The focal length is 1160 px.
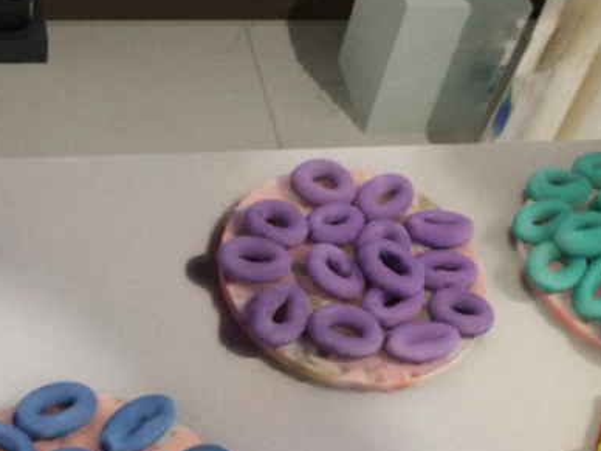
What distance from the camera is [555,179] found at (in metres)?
0.47

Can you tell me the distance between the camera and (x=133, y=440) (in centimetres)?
35.6

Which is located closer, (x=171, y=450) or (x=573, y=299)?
(x=171, y=450)

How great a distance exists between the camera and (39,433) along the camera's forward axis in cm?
35.3

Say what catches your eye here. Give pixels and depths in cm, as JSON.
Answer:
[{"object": "purple ring", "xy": [270, 206], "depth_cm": 43.0}, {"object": "teal ring", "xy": [589, 165], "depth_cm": 48.0}]

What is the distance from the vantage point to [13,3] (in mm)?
455

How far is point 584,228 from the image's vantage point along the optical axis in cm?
44.9

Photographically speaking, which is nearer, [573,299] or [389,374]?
[389,374]

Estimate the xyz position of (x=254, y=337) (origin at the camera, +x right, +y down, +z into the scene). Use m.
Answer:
(-0.016, 0.039, 0.403)

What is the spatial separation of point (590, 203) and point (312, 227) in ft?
0.39

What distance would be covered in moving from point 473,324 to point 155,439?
0.405 feet

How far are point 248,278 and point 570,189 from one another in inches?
5.61

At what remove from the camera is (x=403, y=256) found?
1.367 feet

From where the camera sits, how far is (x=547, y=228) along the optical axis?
0.45 metres

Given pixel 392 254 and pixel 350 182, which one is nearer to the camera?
pixel 392 254

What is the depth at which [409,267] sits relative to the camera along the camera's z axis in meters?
0.41

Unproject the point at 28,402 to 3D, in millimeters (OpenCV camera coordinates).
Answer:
(-85, 55, 357)

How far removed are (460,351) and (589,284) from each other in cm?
6.0
